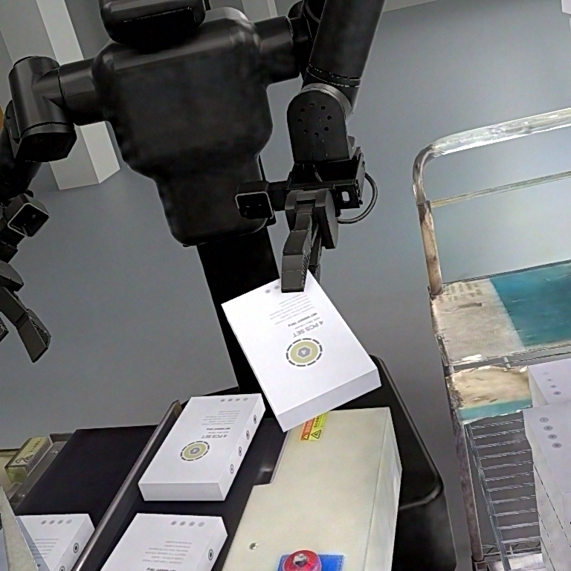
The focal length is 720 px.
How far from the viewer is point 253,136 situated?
1.17 meters

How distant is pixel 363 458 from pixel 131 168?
61.2cm

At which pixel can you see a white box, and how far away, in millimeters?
[296,339], 792 millimeters

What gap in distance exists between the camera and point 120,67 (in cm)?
110.3

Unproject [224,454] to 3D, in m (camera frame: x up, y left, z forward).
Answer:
(-0.220, 0.080, 0.939)

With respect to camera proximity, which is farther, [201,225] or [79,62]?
[201,225]

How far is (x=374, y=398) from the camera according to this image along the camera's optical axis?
1.75 m

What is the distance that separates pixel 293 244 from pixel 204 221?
0.41 meters

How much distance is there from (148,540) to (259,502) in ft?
0.46

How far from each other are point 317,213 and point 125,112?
0.40 metres

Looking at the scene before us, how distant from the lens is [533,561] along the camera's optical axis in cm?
146.5

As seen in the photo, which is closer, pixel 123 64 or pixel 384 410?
pixel 384 410

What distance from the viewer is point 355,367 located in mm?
743

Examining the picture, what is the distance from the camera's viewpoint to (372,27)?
0.91m

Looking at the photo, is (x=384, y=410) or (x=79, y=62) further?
(x=79, y=62)

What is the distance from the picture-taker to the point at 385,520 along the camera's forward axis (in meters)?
0.88

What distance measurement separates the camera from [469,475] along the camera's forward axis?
4.703ft

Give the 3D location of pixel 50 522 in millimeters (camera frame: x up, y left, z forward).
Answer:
(-294, 292, 896)
